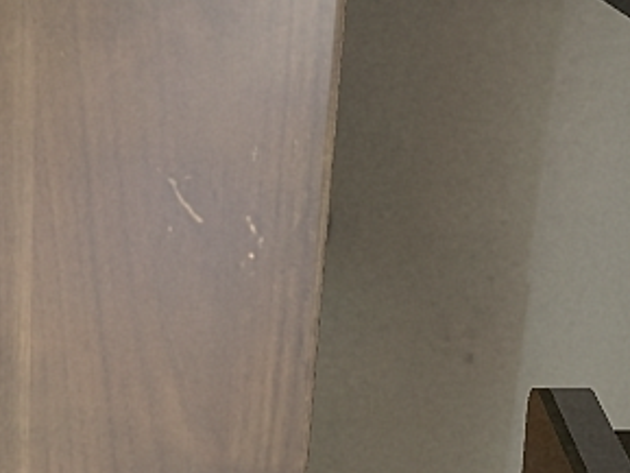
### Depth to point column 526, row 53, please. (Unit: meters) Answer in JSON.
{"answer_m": 1.35}

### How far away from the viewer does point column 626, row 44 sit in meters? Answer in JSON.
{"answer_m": 1.35}

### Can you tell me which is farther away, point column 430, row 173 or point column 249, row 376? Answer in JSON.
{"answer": "point column 430, row 173"}

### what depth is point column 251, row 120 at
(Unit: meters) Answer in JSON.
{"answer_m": 0.46}

